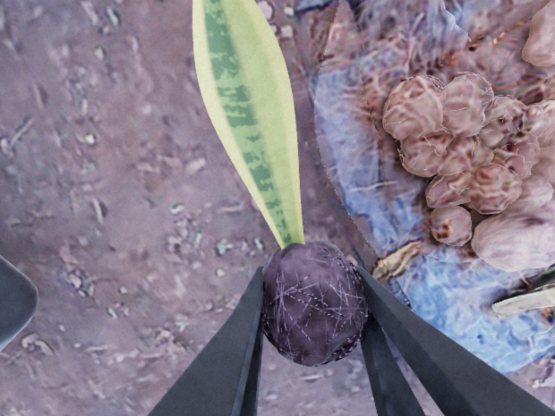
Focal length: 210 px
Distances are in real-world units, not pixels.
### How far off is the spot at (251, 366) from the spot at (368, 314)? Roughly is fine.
5 centimetres.

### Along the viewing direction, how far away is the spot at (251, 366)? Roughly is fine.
8 centimetres.

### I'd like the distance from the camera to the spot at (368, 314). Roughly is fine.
9 centimetres.

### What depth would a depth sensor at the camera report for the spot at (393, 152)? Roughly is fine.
16 centimetres.

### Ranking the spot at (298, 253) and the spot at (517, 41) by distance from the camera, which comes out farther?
The spot at (517, 41).

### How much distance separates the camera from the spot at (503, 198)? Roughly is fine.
14 centimetres.

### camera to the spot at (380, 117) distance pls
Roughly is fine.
16 centimetres.

